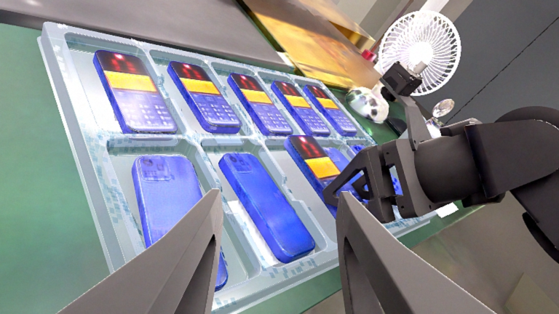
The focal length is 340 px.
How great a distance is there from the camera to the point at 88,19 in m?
0.40

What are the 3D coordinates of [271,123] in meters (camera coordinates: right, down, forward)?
(-0.011, -0.045, 0.450)

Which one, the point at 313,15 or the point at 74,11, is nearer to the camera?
the point at 74,11

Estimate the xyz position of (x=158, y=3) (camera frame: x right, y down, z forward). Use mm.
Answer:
(-193, -244, 535)

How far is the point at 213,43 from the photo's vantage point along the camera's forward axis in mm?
540

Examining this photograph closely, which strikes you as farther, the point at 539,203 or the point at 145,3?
the point at 145,3

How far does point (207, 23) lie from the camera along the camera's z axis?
0.59m

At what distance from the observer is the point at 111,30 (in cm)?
40.8

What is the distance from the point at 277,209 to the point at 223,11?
498mm

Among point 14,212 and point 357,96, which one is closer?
point 14,212

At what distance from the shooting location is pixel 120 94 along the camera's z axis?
1.081ft

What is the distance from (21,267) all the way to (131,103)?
6.87 inches

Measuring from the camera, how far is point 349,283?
9.8 centimetres

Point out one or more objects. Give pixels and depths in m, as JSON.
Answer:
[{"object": "blue phone", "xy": [202, 101], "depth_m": 0.398}, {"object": "white desk fan", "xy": [420, 46], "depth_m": 0.644}]

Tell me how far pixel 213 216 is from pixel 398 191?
1.507 ft

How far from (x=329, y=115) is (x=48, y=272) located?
18.31 inches

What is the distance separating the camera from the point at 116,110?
32.0cm

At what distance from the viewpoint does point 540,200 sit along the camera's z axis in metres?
0.23
